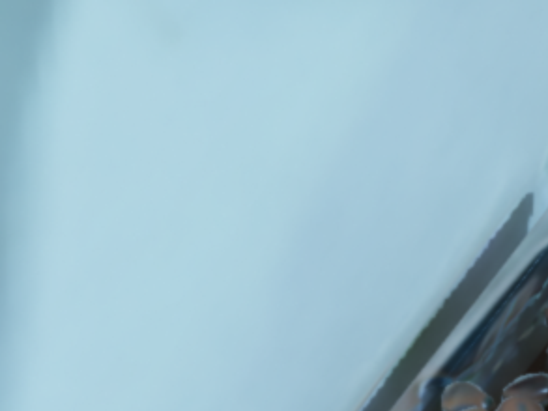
measured depth of the point at (502, 325) ... 78.9 cm
distance from camera to the point at (535, 350) ... 84.8 cm
the point at (524, 339) depth ... 82.4 cm
range to the point at (513, 296) ... 78.0 cm
the point at (535, 350) ↔ the point at (502, 325) distance ... 6.9 cm
the point at (524, 339) / the point at (513, 296) distance ... 5.4 cm
